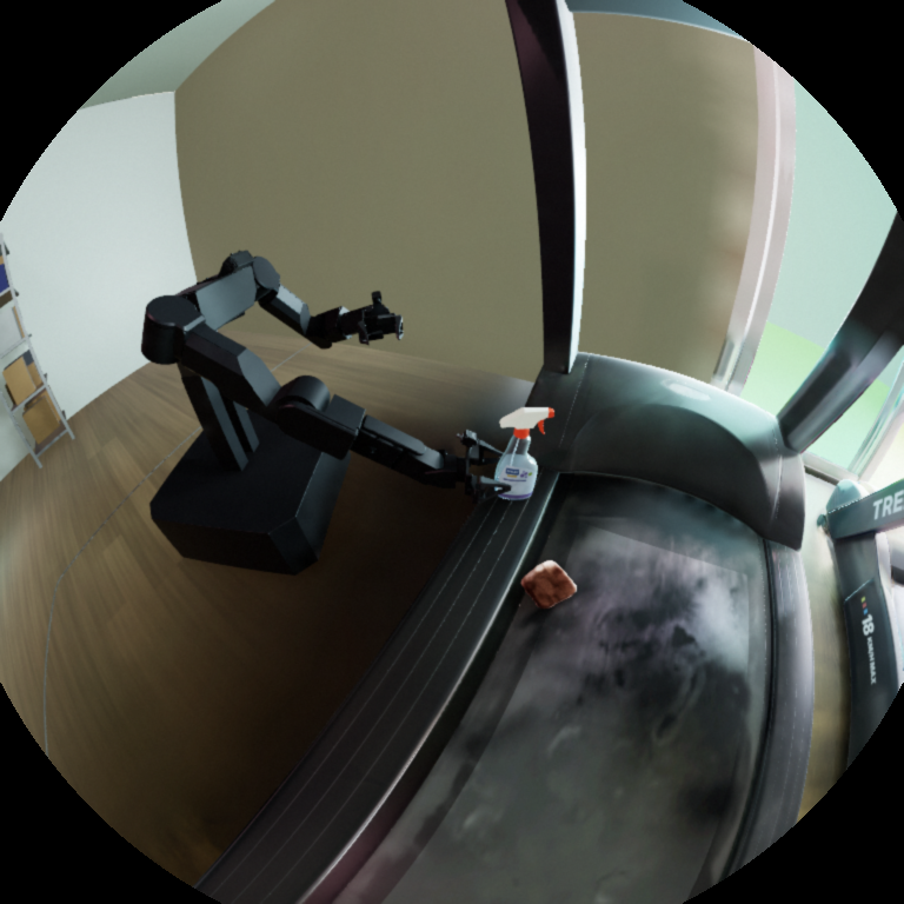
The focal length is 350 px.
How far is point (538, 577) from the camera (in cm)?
65.0
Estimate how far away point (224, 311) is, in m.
0.675
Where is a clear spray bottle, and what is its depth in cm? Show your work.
Pixel: (514, 458)
Edge pixels: (498, 464), (536, 470)
Size in the image = √((536 − 498)² + (470 − 464)²) = 38 px
Real size ≈ 8.7 cm
Distance = focal length × real size / size in the image = 350 × 8.7 / 38 = 80.1 cm
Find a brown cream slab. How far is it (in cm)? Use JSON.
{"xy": [545, 580], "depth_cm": 64.5}
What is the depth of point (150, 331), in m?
0.480
